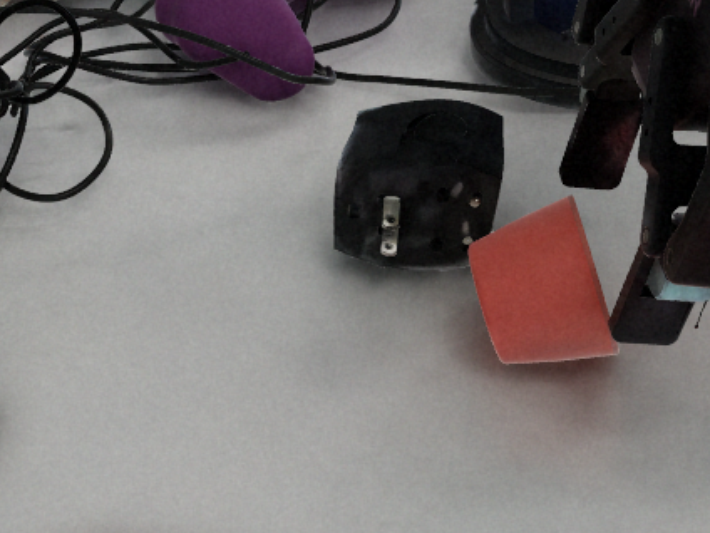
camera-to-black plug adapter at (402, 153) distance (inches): 19.1
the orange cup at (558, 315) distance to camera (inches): 16.7
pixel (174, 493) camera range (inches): 16.7
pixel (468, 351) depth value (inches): 18.4
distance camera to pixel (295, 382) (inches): 18.3
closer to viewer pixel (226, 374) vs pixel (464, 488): pixel (464, 488)
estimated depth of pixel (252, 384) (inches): 18.3
